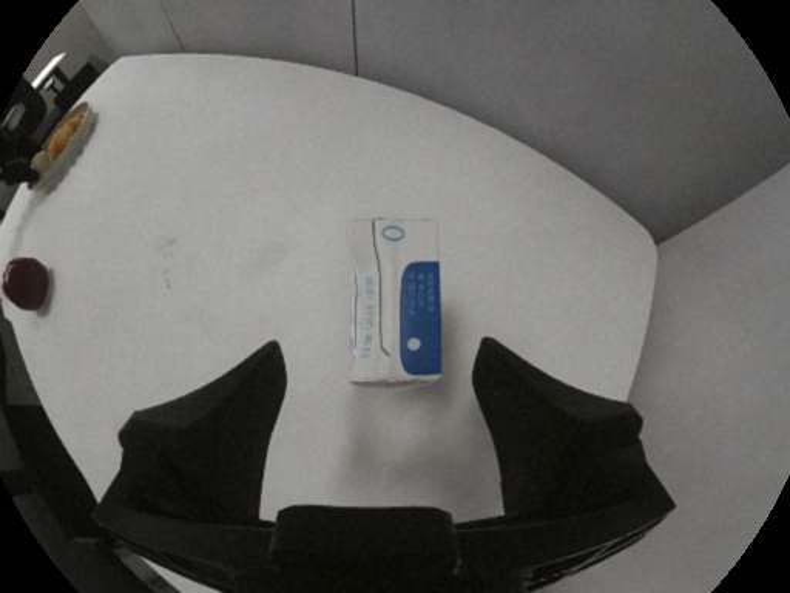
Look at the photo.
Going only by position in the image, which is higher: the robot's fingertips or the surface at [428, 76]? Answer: The surface at [428, 76] is higher in the image.
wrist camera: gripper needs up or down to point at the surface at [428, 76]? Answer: Looks like up.
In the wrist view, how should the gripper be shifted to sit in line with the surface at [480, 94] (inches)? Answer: Move 3.9 inches to the right and 6.4 inches up to align with the surface at [480, 94].
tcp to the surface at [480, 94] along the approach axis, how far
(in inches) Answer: I'd say 7.4 inches.
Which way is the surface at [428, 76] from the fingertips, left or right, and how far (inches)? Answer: Close to 1.9 inches to the right.
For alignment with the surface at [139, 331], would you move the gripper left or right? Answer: Left, that's it.
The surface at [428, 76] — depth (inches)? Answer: The depth is 9.6 inches.
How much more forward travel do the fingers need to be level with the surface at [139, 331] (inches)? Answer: 3.4 inches.
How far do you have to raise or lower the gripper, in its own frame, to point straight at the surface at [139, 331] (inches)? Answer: In the tool frame, the vertical correction needed to align with the surface at [139, 331] is 1.5 inches down.
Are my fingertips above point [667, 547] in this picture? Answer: Yes.
